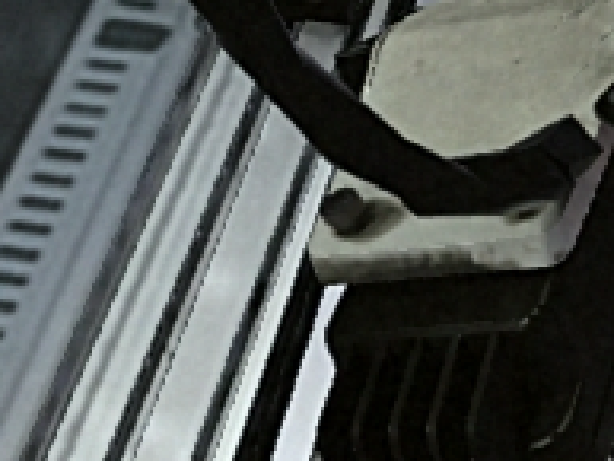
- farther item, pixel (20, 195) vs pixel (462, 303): pixel (20, 195)
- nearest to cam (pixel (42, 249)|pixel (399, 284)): pixel (399, 284)
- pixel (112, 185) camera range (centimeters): 49.4
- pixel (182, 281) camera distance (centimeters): 47.6
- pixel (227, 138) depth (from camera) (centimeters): 50.0
